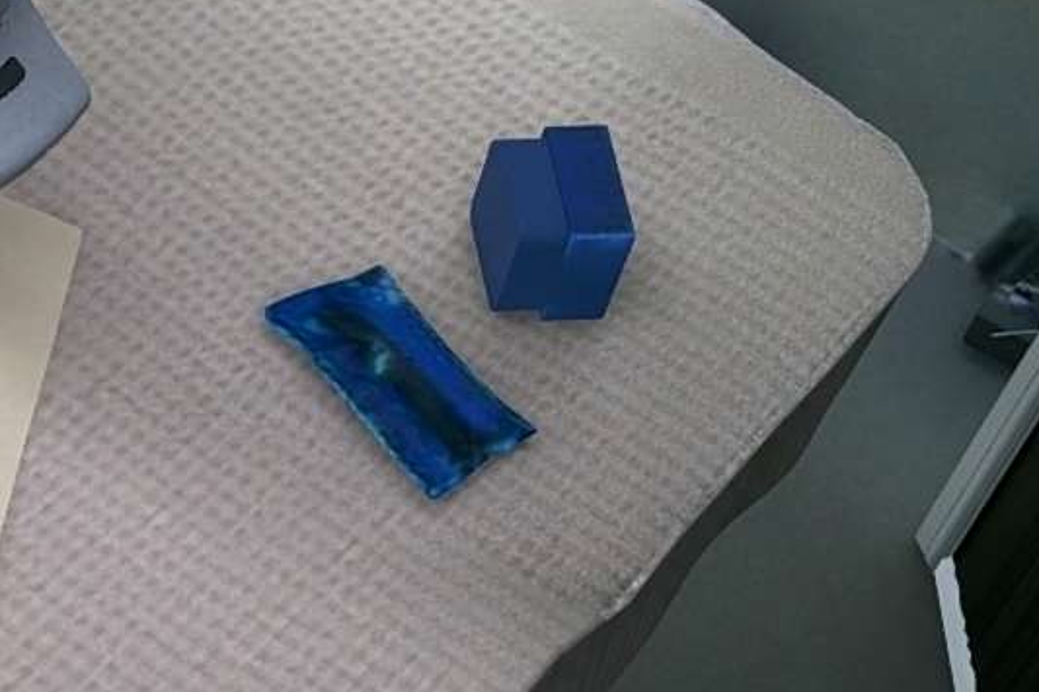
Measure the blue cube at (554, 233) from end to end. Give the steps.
True span ≈ 8.7 cm
Endpoints: (533, 138), (573, 319)
Span in pixels = sqrt((573 - 533)^2 + (319 - 138)^2) = 185 px
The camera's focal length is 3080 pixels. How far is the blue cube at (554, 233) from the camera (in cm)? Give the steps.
Depth = focal length * true span / span in pixels = 3080 * 8.7 / 185 = 144.8 cm
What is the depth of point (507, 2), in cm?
152.8
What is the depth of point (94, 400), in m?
1.351
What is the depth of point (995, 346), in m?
2.405
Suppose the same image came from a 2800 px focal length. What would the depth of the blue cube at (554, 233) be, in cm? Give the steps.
Depth = focal length * true span / span in pixels = 2800 * 8.7 / 185 = 131.7 cm
